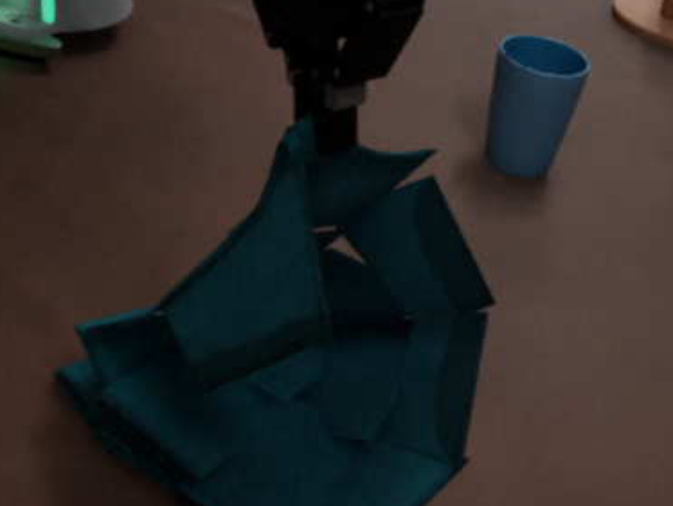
**Question:** As seen in the photo, which lies farther from the camera: the spot at pixel (281, 307) or the spot at pixel (580, 299)?
**Answer:** spot at pixel (580, 299)

**Question:** how far is the wooden mug tree at pixel (639, 20) from the blue cup at pixel (520, 107) in real life
Use centimetres. No need to be exact. Leave out the unit.
**Answer:** 43

**Question:** For the wooden mug tree at pixel (639, 20) and the blue cup at pixel (520, 107), which is farther from the camera?
**Answer:** wooden mug tree

**Question:** Is the camera more than 200 cm away from the spot at pixel (639, 211)? Return a boolean.
**Answer:** false

**Question:** The spot at pixel (80, 42) closer than the spot at pixel (49, 153)? Return a boolean.
**Answer:** false

**Question:** In this picture, how far from the camera is the spot at pixel (171, 382) in centimetres? No need to be exact. Leave out the unit.
**Answer:** 84

**Question:** What's the range from the camera to the spot at pixel (601, 454) in centimetres? No need to be exact. Leave out the unit.
**Answer:** 91

